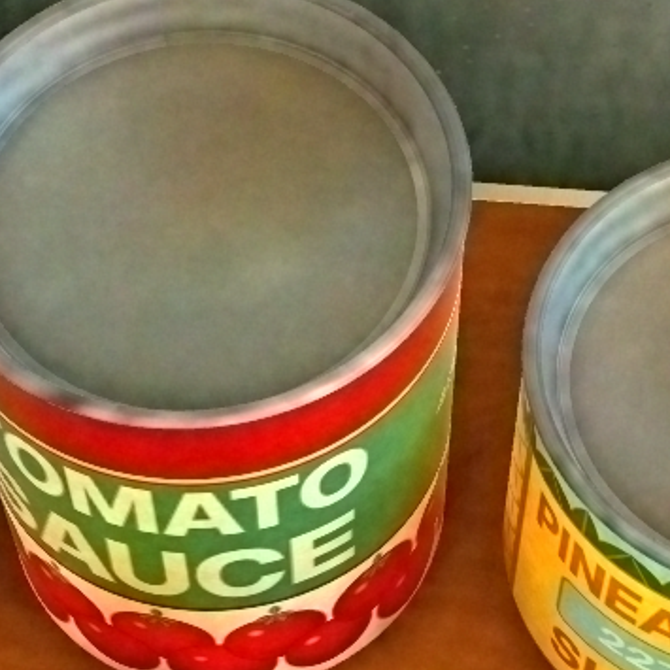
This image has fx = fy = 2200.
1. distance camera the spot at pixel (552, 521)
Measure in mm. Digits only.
288
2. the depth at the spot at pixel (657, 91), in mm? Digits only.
357
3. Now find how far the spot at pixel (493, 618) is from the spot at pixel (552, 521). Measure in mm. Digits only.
41
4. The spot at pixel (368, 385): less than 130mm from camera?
nope
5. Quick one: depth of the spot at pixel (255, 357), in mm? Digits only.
260
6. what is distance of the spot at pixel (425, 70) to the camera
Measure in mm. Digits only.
271
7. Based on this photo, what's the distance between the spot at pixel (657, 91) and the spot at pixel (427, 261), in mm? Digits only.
105
